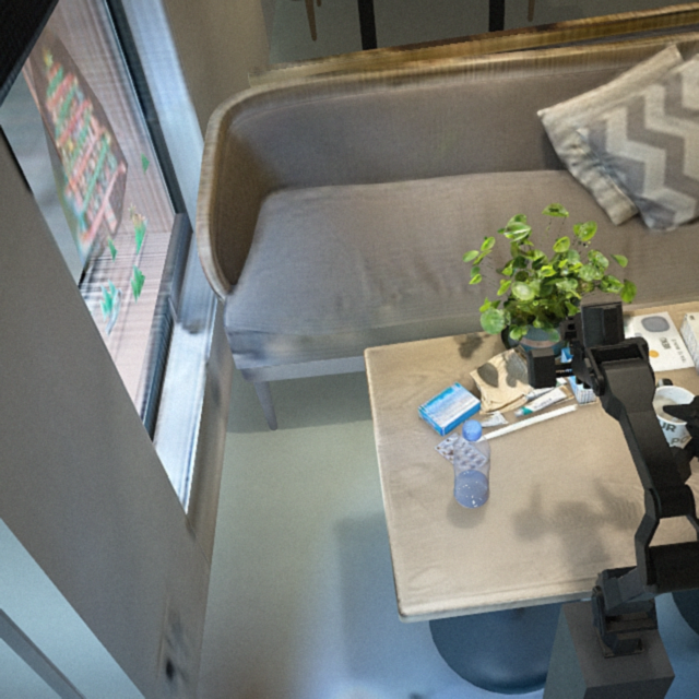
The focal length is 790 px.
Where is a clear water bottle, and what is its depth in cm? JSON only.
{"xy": [472, 462], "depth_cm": 136.8}
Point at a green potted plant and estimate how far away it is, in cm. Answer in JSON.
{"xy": [531, 300], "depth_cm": 153.5}
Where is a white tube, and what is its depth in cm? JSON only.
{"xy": [545, 399], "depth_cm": 162.3}
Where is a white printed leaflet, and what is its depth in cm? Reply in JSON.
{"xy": [663, 332], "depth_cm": 173.0}
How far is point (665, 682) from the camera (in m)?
1.259
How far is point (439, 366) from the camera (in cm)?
173.1
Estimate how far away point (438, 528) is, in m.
1.461
